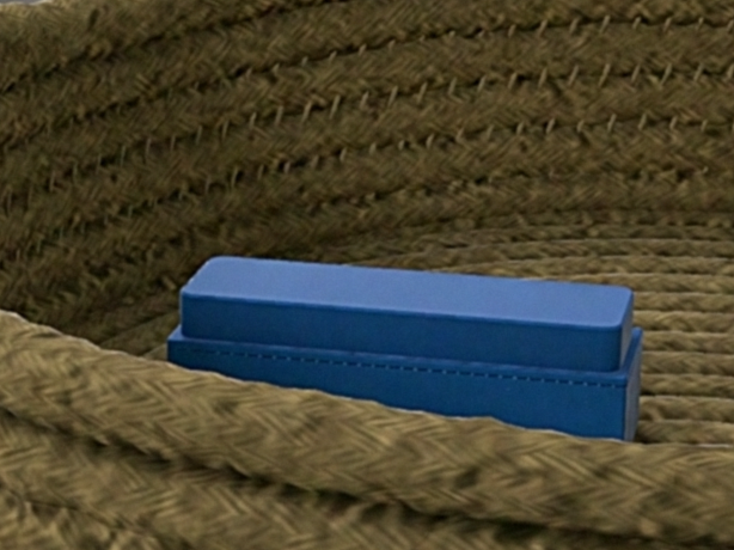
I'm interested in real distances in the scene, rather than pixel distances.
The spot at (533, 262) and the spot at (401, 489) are 0.180 m apart.
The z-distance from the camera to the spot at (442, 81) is 0.375 m.
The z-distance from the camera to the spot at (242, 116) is 0.361 m.
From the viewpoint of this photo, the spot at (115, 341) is 0.339 m away.
